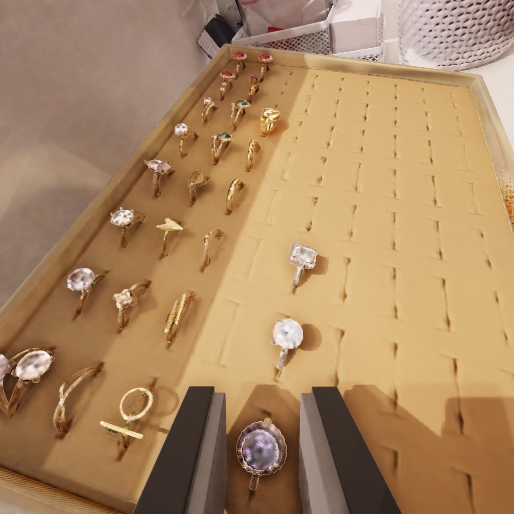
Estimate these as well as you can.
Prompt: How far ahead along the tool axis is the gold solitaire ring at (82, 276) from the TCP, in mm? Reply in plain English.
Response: Approximately 37 mm.

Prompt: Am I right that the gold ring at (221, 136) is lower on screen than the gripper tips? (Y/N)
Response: N.

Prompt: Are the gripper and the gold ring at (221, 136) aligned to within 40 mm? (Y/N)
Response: N

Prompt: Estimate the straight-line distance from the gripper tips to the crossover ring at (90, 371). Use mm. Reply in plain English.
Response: My estimate: 60 mm.

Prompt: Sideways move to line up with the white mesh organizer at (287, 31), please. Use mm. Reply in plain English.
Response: Best guess: 28 mm to the right.

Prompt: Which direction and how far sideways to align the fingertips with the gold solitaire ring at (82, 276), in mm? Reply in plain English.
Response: About 66 mm to the left.

